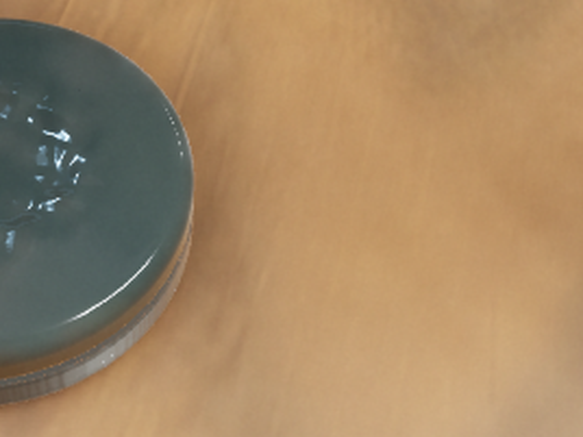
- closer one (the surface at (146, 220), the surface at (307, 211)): The surface at (146, 220).
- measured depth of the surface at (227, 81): 151mm.
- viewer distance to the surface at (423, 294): 137mm.
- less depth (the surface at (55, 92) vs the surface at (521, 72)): The surface at (55, 92).
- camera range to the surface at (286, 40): 157mm.
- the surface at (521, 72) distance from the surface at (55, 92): 72mm.
